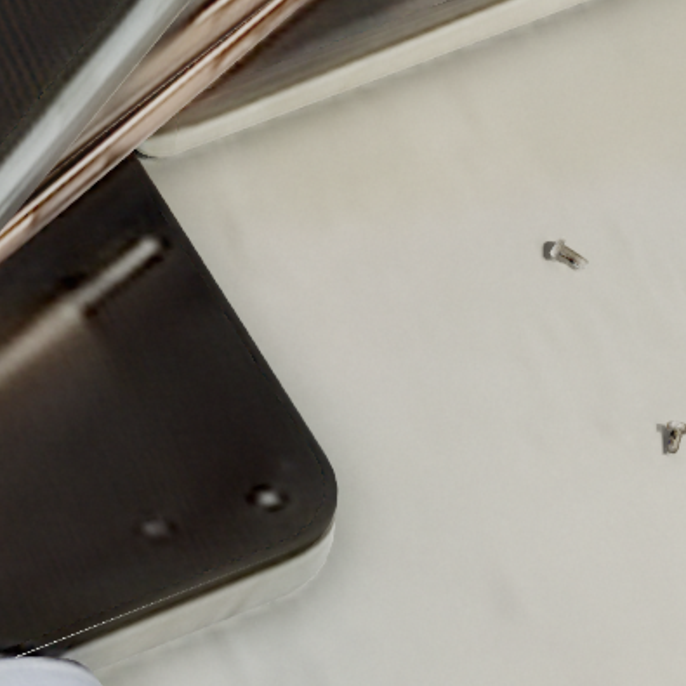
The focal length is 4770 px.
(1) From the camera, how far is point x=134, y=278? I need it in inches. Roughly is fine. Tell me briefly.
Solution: Its depth is about 21 inches.
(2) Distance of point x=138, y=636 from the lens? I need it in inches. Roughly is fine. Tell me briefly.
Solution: Somewhere near 20 inches.
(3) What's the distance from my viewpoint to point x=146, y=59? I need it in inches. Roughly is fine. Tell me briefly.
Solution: Looks like 20 inches.
